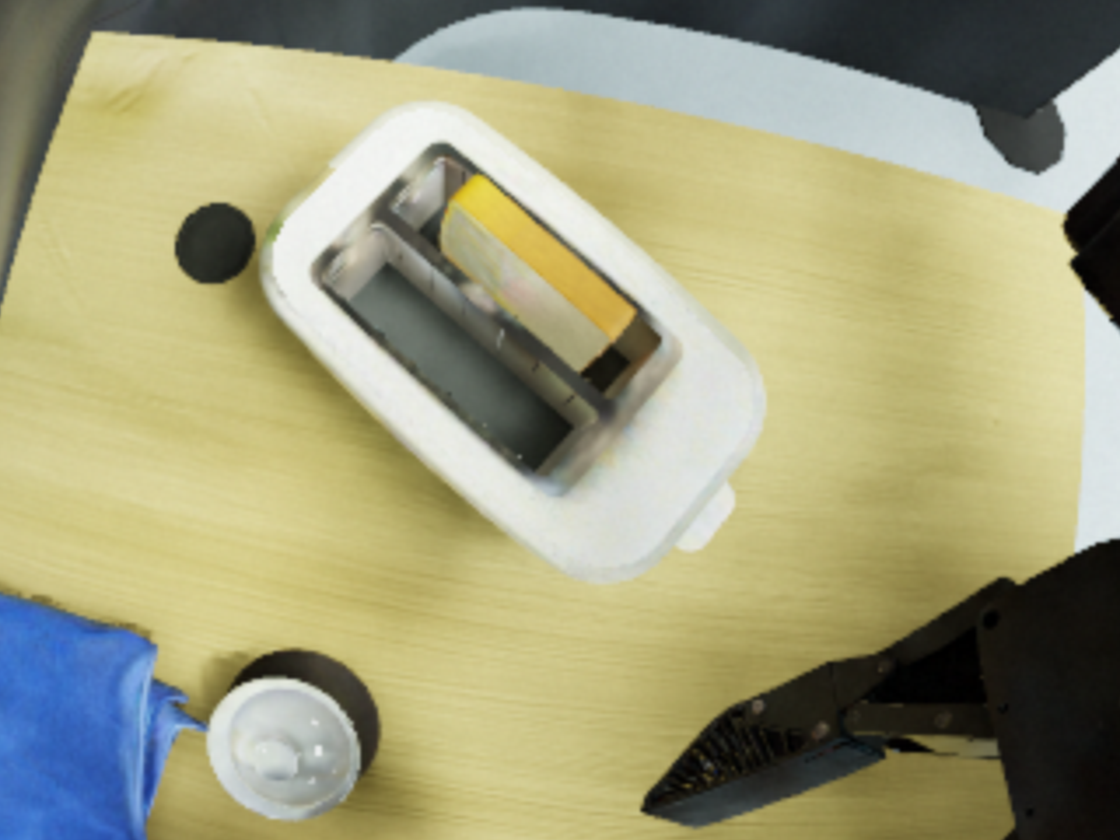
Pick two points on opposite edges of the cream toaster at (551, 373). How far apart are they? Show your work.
True size ≈ 24.7 cm
Opposite edges: (325, 167), (720, 527)
Size in the image = √((720 - 325)² + (527 - 167)²) = 534 px
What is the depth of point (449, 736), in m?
0.447
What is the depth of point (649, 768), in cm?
44.5
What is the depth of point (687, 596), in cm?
47.0
